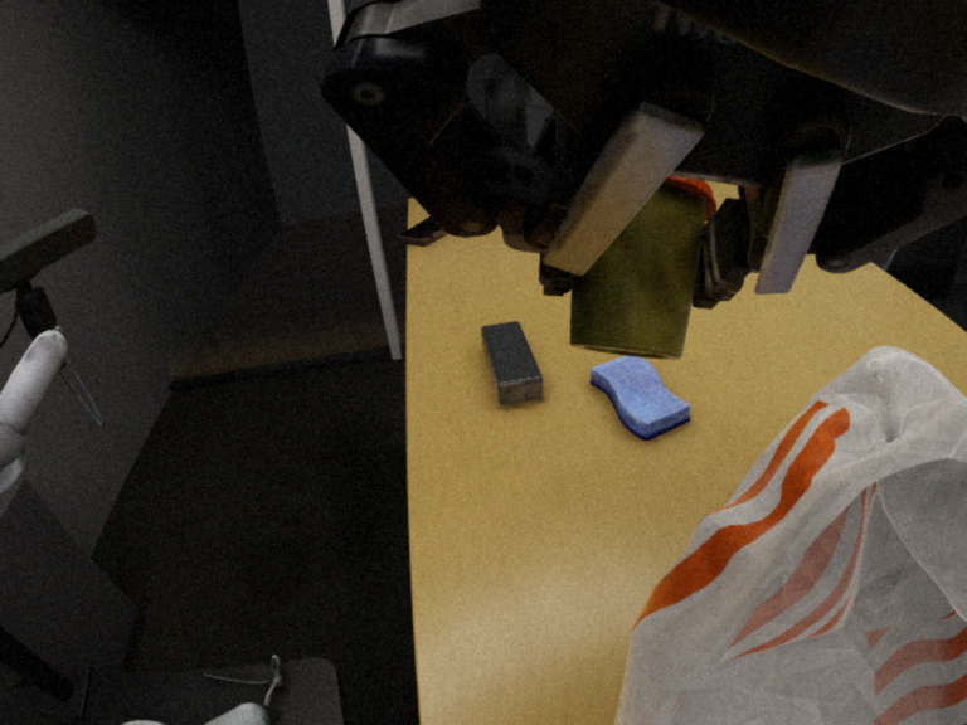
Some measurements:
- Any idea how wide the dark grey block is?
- About 0.052 m, judging by the image.
